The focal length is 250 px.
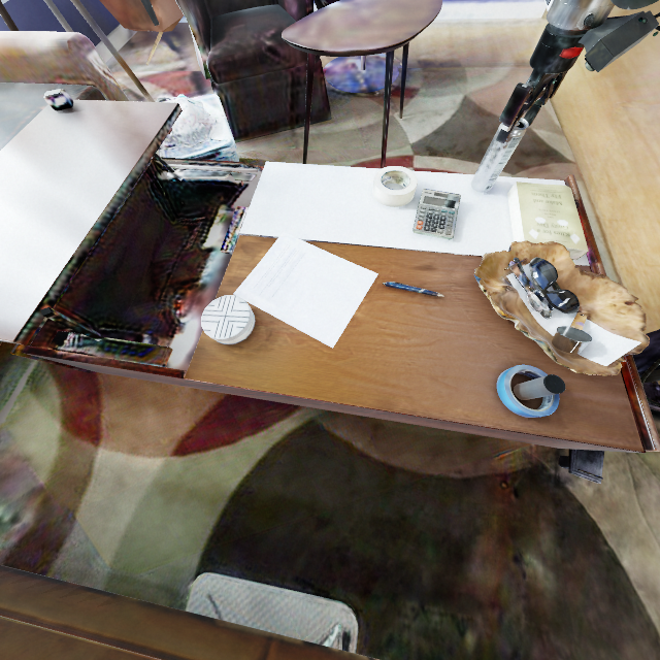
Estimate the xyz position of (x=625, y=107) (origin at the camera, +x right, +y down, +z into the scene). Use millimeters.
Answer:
(1756, -1321, 1475)

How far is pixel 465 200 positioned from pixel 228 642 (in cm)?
115.9

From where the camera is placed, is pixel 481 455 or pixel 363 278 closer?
pixel 363 278

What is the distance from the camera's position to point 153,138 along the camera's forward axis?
606mm

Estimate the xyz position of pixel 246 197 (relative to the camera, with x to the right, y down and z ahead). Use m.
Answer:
(-0.303, -0.483, 0.905)

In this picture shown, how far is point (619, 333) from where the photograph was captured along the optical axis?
0.476 metres

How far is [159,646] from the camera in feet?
1.558

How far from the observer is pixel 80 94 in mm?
906

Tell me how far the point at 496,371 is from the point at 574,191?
0.575 metres

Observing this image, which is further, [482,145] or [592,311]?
[482,145]

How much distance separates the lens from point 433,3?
3.072ft

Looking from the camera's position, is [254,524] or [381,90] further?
[381,90]

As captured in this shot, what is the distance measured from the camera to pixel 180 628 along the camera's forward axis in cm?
52.0

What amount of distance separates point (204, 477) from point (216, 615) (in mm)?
329

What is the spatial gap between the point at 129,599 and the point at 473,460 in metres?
0.969

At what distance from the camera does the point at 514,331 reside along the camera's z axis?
0.527m

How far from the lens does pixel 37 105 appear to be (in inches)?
34.37
